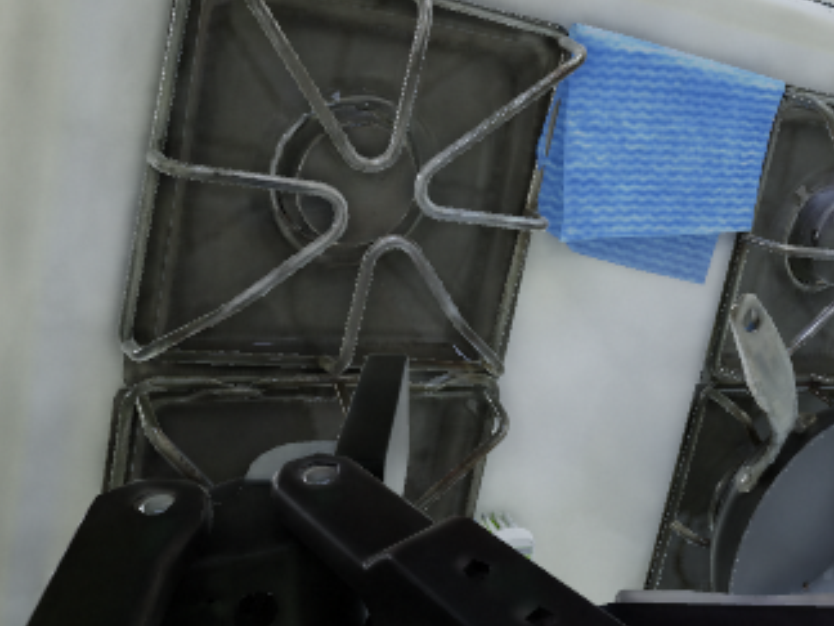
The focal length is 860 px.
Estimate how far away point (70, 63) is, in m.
0.379
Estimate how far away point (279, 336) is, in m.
0.485
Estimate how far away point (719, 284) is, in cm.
61.2
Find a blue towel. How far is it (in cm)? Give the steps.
Position in the image: (657, 179)
Edge pixels: (622, 265), (680, 51)
Span in the image = sqrt((680 - 622)**2 + (265 - 51)**2) = 222 px
True span ~ 14.0 cm
Depth = focal length * true span / span in the image = 860 * 14.0 / 222 = 54.2 cm
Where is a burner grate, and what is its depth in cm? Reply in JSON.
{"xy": [397, 140], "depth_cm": 42.8}
